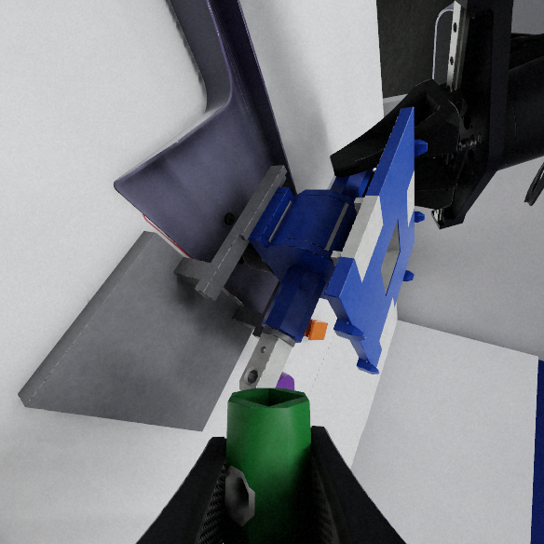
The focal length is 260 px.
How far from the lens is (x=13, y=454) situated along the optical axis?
0.12m

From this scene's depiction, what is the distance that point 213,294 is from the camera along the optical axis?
0.15 m

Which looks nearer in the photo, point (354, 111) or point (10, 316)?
point (10, 316)

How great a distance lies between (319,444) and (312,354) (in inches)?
13.19

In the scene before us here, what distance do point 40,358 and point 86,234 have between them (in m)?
0.06

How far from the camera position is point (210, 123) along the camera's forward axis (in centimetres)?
17.9

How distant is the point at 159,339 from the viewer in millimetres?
164

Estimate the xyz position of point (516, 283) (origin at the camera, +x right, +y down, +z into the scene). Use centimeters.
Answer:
(59.3, 2.8, 65.2)

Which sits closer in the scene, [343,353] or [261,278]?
[261,278]

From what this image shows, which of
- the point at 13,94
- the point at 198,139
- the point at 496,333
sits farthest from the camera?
the point at 496,333

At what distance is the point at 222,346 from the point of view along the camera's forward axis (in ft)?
0.70

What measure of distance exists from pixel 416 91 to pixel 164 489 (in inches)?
13.35

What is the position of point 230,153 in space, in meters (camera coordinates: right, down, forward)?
(-0.031, -0.089, 0.197)

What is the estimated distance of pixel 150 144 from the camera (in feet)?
0.49

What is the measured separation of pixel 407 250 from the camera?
0.19 m

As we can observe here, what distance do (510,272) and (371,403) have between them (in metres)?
0.56

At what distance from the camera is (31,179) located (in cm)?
11.2
